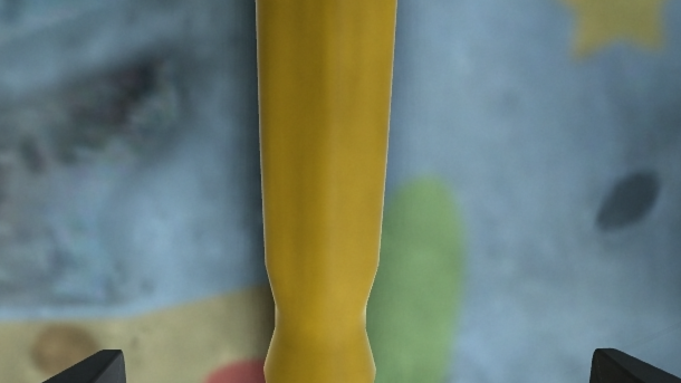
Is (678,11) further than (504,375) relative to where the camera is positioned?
No

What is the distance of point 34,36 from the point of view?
17.2 centimetres

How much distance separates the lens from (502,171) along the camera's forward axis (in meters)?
0.185

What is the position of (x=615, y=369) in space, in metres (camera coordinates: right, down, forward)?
(0.033, 0.021, 0.132)

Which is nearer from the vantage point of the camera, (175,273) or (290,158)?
(290,158)

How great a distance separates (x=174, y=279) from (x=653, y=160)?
0.273ft

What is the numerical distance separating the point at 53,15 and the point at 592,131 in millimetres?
88

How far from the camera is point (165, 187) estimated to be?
7.23 inches

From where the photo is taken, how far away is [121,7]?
17.1 cm

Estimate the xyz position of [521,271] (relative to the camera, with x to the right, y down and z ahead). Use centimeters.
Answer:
(3.1, 1.4, 19.2)

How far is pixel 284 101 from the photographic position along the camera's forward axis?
15.8 centimetres

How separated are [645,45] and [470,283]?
50 millimetres

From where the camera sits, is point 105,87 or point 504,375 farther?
point 504,375

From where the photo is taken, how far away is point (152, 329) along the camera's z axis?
0.195m

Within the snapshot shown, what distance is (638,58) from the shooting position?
6.99 inches

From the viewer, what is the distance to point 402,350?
19.8cm

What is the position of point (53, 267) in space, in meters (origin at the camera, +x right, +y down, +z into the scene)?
(-0.049, 0.013, 0.189)

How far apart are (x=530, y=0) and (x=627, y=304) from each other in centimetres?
5.8

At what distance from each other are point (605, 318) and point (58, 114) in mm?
100

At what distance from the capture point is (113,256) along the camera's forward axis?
0.618 ft

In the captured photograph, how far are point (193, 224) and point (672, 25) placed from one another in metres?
0.084
